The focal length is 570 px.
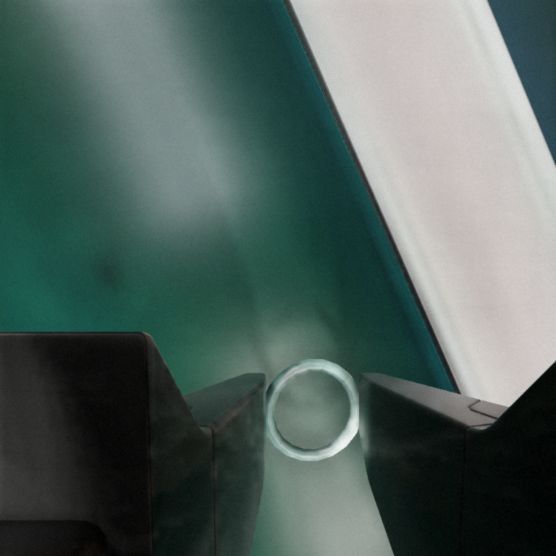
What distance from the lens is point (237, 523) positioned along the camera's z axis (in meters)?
0.078

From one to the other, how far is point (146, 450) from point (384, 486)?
60 mm

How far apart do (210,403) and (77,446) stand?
35 mm

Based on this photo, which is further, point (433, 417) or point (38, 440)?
point (433, 417)

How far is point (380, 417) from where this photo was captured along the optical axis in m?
0.094

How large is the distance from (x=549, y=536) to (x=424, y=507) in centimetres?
2.9

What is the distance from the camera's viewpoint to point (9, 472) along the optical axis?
0.044 m

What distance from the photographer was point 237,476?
0.078 m

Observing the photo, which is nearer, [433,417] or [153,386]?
[153,386]

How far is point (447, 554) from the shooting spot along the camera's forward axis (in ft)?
0.225

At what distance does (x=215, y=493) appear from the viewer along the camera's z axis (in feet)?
0.213

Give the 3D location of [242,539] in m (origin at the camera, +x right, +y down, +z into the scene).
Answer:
(-0.005, 0.038, 0.082)

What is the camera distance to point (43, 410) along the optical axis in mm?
43

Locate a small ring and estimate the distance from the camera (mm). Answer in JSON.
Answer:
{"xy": [276, 436], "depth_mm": 113}

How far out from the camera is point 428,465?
0.243 feet

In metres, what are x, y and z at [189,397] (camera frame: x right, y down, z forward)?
(-0.013, 0.017, 0.083)

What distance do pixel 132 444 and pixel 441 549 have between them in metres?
0.046

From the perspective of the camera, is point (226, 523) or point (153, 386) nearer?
point (153, 386)
